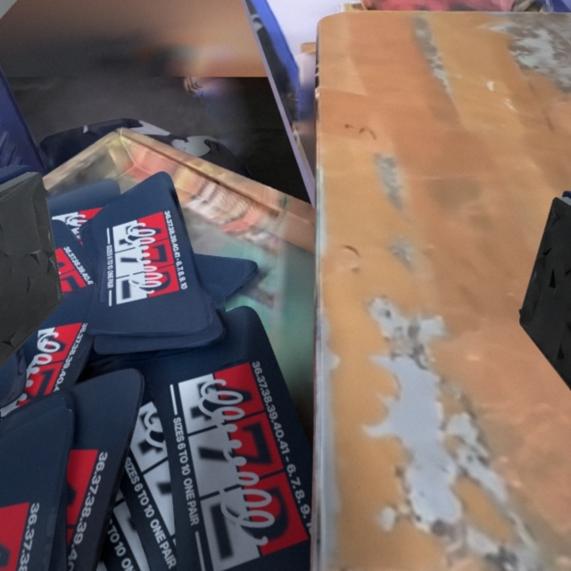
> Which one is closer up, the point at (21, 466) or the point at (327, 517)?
That would be the point at (327, 517).
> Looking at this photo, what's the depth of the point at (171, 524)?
Its depth is about 265mm.
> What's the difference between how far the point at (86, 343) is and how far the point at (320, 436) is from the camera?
The gap is 166mm.
